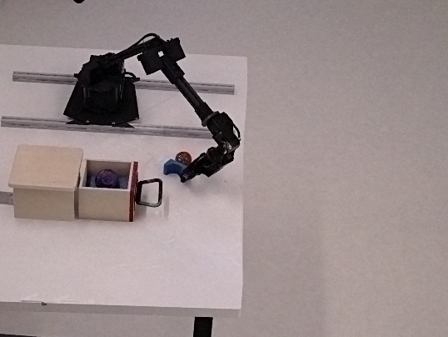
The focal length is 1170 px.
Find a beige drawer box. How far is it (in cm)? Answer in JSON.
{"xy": [45, 166], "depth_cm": 261.2}
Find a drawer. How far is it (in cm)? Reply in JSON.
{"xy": [91, 204], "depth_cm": 261.6}
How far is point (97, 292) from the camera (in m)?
2.460
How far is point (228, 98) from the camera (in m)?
3.079
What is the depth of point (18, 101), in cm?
298.9
